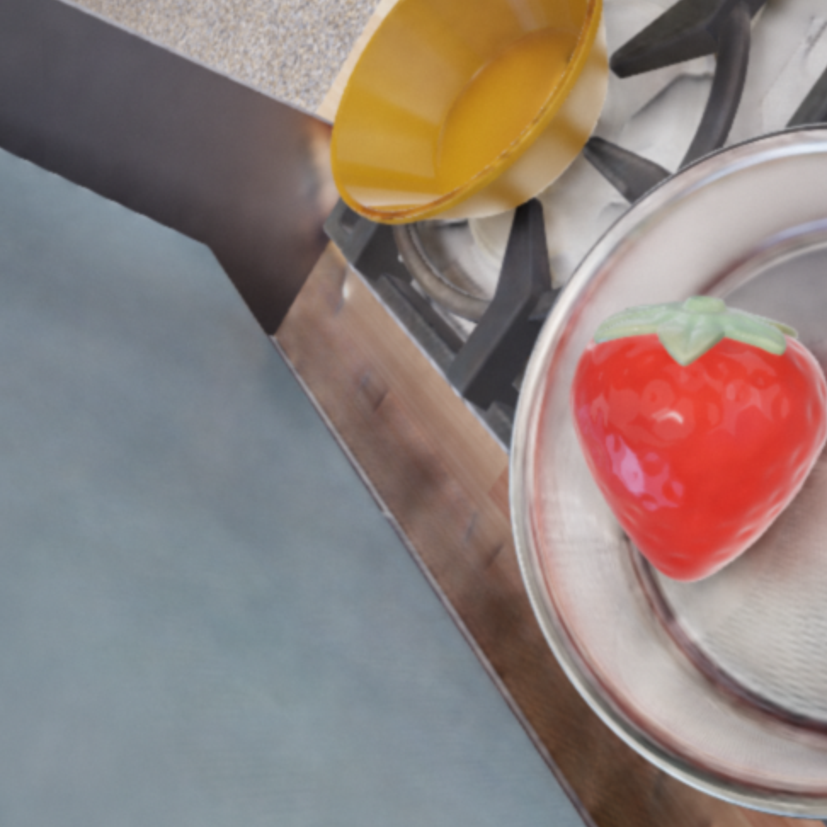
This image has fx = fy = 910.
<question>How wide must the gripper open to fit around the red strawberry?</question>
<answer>37 millimeters</answer>
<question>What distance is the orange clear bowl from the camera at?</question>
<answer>232 millimeters</answer>
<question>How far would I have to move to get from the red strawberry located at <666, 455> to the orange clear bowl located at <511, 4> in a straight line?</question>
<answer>147 millimeters</answer>
